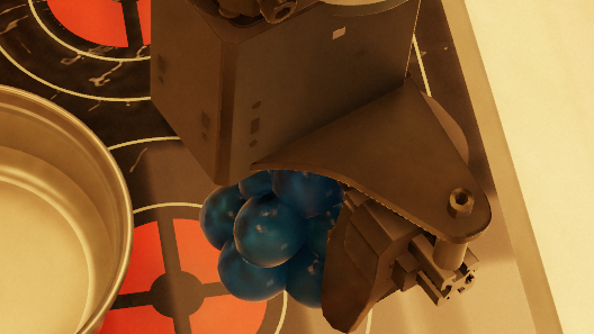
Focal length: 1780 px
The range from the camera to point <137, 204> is 20.1 inches.
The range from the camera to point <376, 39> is 13.7 inches.
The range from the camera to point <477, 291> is 19.7 inches.
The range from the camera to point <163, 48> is 13.7 inches.
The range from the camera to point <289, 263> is 16.2 inches.
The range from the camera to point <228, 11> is 12.5 inches.
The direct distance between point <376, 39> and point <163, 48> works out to 1.6 inches.
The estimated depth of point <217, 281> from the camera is 19.6 inches.
